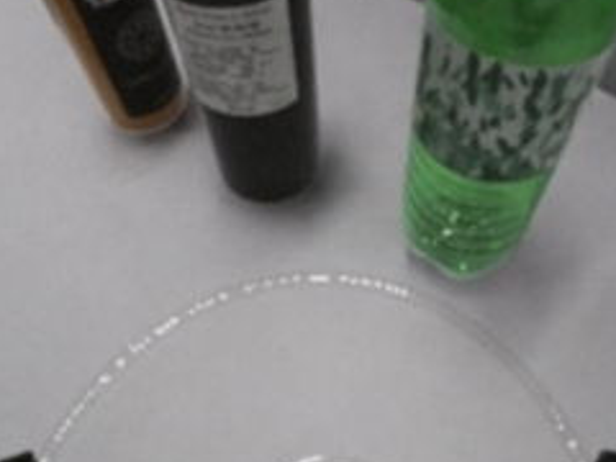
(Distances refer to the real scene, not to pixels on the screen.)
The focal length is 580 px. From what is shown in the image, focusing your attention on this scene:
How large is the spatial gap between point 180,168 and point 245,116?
9.5 centimetres

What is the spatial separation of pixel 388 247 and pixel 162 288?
0.12m

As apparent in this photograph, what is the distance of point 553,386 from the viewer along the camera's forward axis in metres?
0.27

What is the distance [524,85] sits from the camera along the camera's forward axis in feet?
0.54

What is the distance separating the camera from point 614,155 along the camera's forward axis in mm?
324

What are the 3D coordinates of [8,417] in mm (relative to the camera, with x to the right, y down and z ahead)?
(-129, 79, 281)

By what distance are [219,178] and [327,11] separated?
0.511 feet

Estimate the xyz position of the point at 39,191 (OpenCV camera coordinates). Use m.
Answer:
(-0.148, -0.025, 0.340)

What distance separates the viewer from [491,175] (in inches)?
8.04

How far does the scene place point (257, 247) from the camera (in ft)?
1.02

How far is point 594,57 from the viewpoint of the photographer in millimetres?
157

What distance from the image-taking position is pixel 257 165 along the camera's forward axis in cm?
29.1

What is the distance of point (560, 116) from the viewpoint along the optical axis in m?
0.18

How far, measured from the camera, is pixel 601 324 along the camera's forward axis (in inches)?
10.94

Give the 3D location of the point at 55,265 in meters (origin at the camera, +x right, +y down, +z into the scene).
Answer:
(-0.127, 0.015, 0.316)
